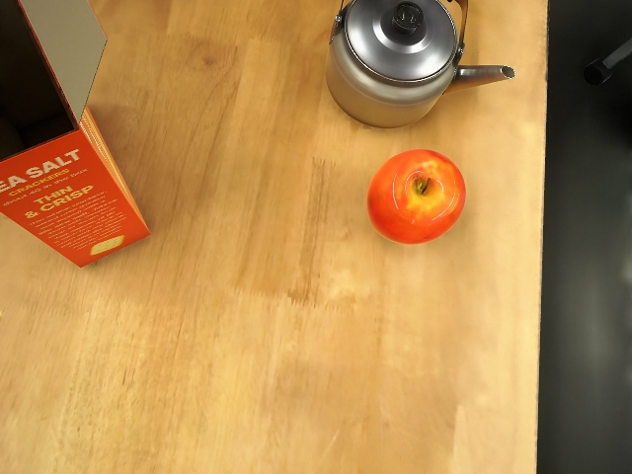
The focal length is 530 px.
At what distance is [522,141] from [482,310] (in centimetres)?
17.4

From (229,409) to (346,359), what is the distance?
0.329ft

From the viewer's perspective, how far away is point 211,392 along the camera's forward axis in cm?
41.6

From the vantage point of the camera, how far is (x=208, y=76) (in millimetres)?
490

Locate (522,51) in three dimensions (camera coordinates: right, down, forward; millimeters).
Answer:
(211, -189, 543)

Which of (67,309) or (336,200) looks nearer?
(67,309)

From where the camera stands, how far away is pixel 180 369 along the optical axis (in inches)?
16.45

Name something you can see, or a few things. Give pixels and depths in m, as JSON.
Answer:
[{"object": "metal kettle", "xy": [395, 99], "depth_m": 0.441}, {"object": "red apple", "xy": [420, 189], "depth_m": 0.406}, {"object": "silver lid", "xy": [376, 35], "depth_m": 0.430}]

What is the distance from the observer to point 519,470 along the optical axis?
0.43 m

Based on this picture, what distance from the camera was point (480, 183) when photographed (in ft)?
1.63

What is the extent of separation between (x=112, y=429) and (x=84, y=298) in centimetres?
10.3

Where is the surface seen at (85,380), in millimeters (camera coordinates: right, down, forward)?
(-177, 110, 407)

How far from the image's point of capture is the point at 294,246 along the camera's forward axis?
0.46 m

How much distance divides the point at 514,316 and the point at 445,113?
20.1cm

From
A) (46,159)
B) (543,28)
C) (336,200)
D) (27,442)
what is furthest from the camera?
(543,28)

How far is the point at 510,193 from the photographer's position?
19.57 inches

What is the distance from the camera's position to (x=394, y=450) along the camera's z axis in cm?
42.2

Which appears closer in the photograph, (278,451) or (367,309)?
(278,451)
